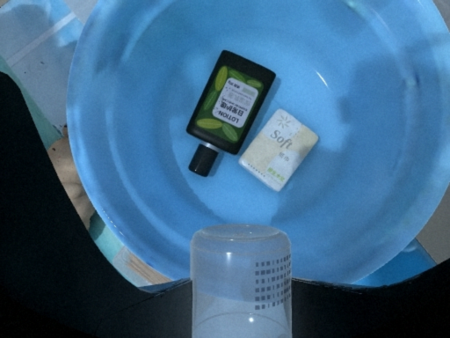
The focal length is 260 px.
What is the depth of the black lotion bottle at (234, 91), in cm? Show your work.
True size ≈ 8.9 cm
Endpoints: (208, 147), (250, 60)
Size in pixels = sqrt((250 - 208)^2 + (147 - 60)^2) = 97 px
Distance from the camera = focal length * true size / size in pixels = 260 * 8.9 / 97 = 23.9 cm
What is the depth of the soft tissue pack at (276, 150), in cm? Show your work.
True size ≈ 6.6 cm
Endpoints: (257, 177), (299, 121)
Size in pixels = sqrt((299 - 257)^2 + (177 - 121)^2) = 70 px
Distance from the camera = focal length * true size / size in pixels = 260 * 6.6 / 70 = 24.5 cm
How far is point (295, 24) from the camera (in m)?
0.23
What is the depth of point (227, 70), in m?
0.24
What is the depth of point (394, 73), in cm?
19.4
